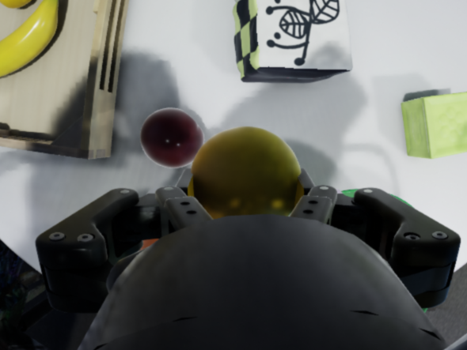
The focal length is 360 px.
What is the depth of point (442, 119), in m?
0.28
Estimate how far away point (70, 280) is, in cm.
9.7
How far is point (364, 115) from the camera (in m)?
0.34
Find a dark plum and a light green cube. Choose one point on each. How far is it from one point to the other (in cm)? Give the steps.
Dark plum: pixel (180, 131), depth ≈ 29.6 cm
Light green cube: pixel (453, 129), depth ≈ 28.1 cm
Difference across the image ≈ 23.8 cm
Depth difference = 29.6 − 28.1 = 1.5 cm
Distance = √(difference across the image² + depth difference²) = √(23.8² + 1.5²) = 23.8 cm
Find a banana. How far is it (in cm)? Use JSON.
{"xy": [43, 28], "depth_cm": 32.1}
